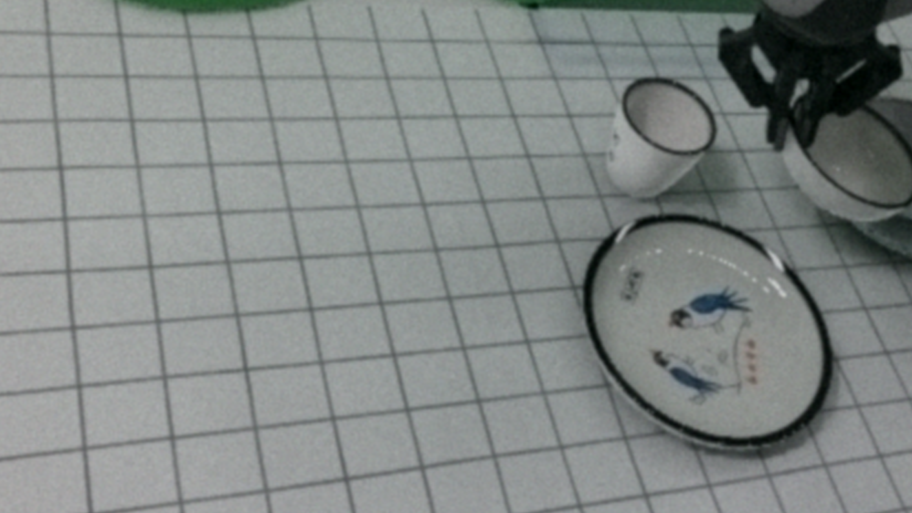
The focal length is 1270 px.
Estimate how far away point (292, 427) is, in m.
0.75
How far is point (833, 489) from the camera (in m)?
0.85
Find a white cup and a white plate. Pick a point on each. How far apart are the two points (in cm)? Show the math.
White cup: pixel (650, 116), depth: about 96.4 cm
White plate: pixel (714, 299), depth: about 91.7 cm
Offset in the image plane: about 14.2 cm
Depth offset = 96.4 - 91.7 = 4.7 cm
Total distance = sqrt(offset in the image plane^2 + depth offset^2) = sqrt(14.2^2 + 4.7^2) = 15.0 cm
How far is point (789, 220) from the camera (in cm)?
100.7
